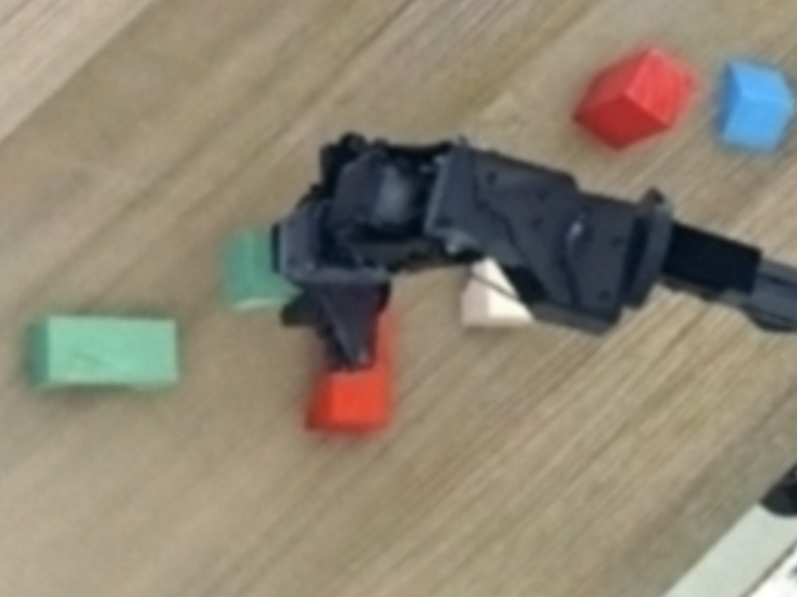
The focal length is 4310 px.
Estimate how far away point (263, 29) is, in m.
2.009
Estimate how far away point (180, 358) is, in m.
1.968
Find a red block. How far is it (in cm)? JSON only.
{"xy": [623, 87], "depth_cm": 201.7}
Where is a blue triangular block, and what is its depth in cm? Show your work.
Location: (767, 93)
Edge pixels: (747, 147), (763, 68)
Size in the image = sqrt((763 - 747)**2 + (147 - 68)**2) = 81 px
Actual size ~ 4.0 cm
Depth = focal length * actual size / size in the image = 4310 * 4.0 / 81 = 212.8 cm
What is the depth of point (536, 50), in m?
2.060
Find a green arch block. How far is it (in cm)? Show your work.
Location: (140, 361)
Edge pixels: (28, 353), (175, 353)
Size in the image = 175 - 28 = 147 px
Actual size ~ 6.6 cm
Depth = focal length * actual size / size in the image = 4310 * 6.6 / 147 = 193.5 cm
